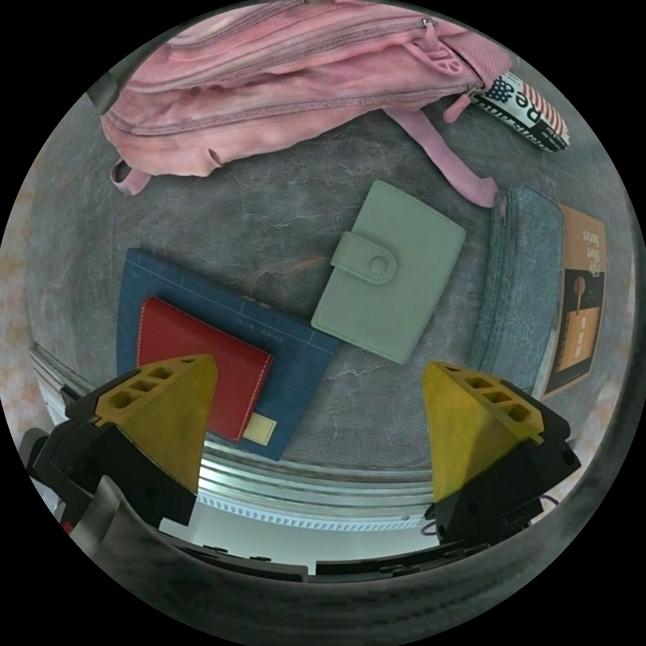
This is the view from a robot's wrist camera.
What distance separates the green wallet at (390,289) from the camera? 5.3 inches
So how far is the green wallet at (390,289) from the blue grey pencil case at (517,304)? 3.6 inches
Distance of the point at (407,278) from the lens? 5.2 inches
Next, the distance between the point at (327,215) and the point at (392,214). 1.6 inches
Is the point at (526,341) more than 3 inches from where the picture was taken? yes
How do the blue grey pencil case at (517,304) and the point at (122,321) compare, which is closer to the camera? the blue grey pencil case at (517,304)
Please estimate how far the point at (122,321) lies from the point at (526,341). 12.8 inches
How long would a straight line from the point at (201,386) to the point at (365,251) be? 4.4 inches
